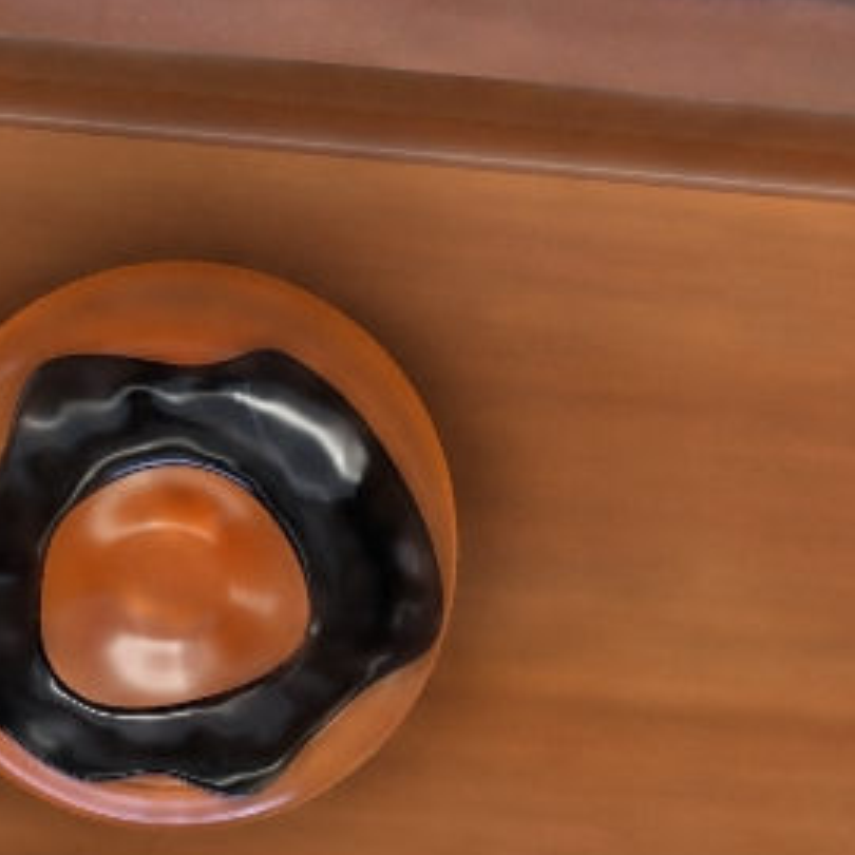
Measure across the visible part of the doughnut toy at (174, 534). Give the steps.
Physical span ~ 6.0 cm
Opposite edges: (174, 262), (174, 829)
Apparent span = 829 - 262 = 567 px
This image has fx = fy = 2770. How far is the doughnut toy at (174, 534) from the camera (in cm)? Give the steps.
Distance from the camera = focal length * physical span / apparent span = 2770 * 6.0 / 567 = 29.3 cm
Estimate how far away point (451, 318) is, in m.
0.306
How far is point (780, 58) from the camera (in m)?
1.003
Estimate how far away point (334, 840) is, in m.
0.321
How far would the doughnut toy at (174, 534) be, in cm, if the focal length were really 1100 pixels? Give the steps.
Distance from the camera = focal length * physical span / apparent span = 1100 * 6.0 / 567 = 11.6 cm
